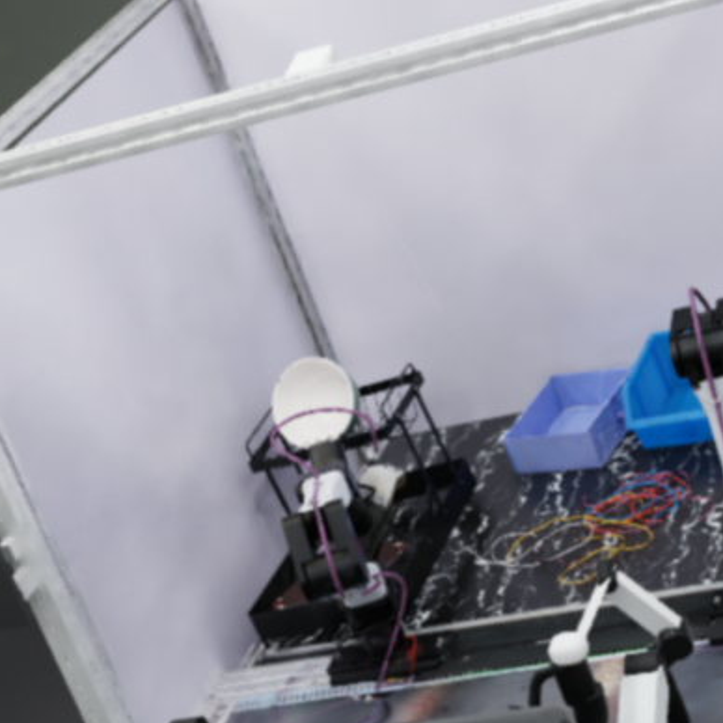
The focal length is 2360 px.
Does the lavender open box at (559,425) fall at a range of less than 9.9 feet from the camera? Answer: nope
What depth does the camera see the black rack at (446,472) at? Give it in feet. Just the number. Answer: 13.3
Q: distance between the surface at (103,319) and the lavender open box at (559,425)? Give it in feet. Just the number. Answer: 3.0
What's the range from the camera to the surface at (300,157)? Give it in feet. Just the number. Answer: 13.7
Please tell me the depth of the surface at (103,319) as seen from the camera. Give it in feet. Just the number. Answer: 12.0
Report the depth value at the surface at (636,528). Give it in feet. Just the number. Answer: 12.3
